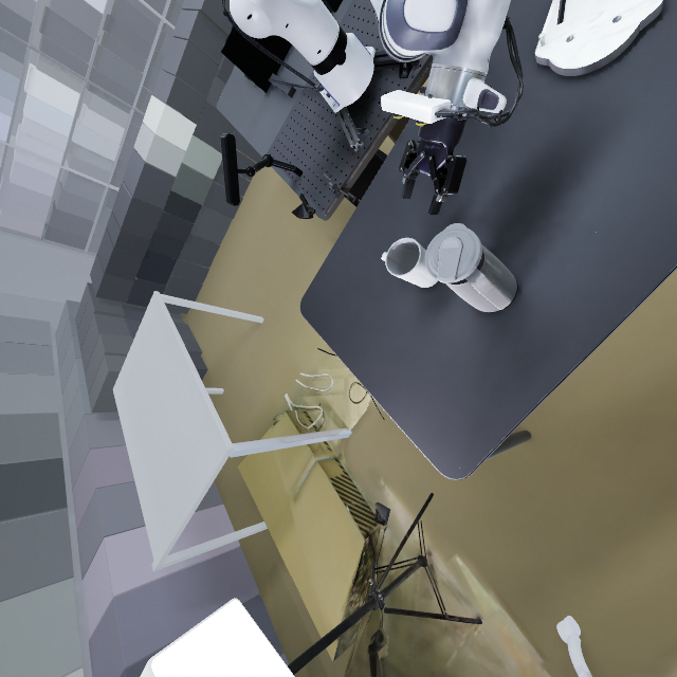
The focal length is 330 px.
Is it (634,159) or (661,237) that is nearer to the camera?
(661,237)

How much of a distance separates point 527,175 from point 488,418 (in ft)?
1.658

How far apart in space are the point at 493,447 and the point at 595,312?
0.307 metres

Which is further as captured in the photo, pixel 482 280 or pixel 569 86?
pixel 569 86

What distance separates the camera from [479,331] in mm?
690

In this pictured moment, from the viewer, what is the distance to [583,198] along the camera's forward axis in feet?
1.979

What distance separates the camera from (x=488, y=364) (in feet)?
2.200

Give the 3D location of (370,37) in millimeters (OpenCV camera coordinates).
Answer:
(101, -942, 1019)

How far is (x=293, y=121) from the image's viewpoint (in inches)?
47.98

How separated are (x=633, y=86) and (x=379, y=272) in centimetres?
57.7

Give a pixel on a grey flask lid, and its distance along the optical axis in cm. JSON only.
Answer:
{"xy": [459, 251], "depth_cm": 49.3}

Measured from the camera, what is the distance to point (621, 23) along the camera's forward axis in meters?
0.584

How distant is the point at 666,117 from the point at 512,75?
0.319 m

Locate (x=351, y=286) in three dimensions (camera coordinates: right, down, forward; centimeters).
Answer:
(3.8, -15.0, 93.2)

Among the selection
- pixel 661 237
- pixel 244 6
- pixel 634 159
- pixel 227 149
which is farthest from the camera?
pixel 227 149

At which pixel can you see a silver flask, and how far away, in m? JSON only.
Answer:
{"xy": [488, 293], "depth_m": 0.505}

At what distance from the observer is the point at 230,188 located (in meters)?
0.886

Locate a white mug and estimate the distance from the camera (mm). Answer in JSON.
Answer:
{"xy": [410, 264], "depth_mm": 780}

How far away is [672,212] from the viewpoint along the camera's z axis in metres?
0.524

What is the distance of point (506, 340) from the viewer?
25.78 inches
